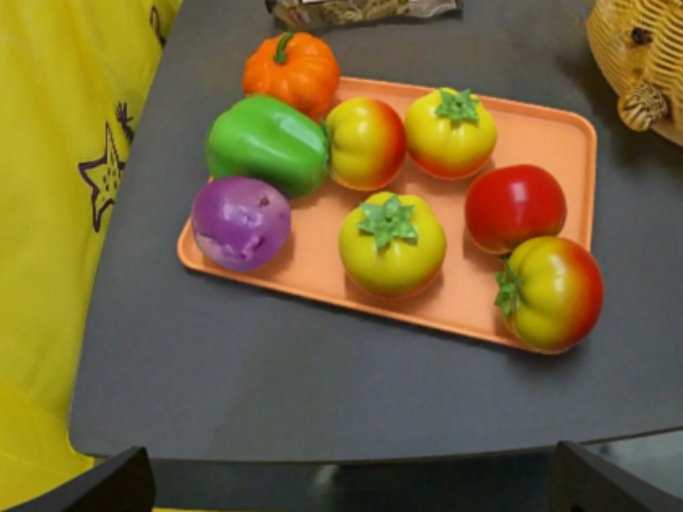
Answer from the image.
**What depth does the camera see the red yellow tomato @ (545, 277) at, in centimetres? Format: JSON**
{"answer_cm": 29.8}

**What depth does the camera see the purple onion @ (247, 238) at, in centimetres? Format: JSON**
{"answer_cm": 36.8}

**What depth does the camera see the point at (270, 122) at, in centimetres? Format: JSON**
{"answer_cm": 39.0}

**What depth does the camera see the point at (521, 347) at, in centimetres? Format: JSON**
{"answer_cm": 33.9}

